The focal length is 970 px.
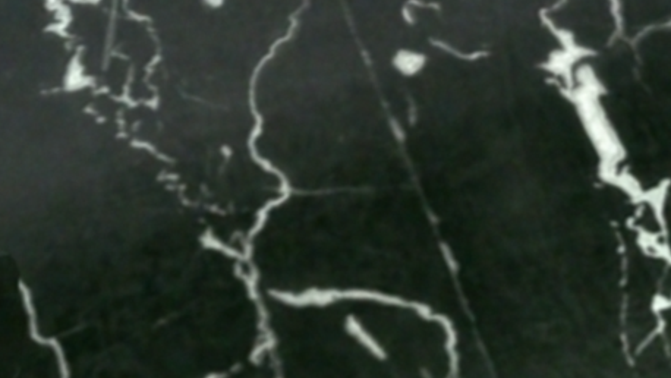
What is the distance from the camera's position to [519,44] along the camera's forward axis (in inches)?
8.83

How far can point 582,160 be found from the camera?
21.2 centimetres

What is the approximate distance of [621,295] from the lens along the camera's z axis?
0.657 ft

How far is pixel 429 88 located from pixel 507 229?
0.038 meters

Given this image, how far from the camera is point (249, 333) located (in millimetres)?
202

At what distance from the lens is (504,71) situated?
0.222 metres

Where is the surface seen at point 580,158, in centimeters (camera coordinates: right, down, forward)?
(5.4, -0.7, 21.2)

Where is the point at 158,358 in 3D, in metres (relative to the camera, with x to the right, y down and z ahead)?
(-0.036, 0.035, 0.201)

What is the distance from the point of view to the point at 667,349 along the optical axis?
0.641ft

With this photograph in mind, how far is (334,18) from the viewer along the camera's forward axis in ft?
0.754

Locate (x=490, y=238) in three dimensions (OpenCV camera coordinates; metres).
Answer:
(0.033, 0.010, 0.207)

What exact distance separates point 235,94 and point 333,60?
0.078 ft

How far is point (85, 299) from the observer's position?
0.206 meters

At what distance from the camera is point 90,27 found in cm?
23.2
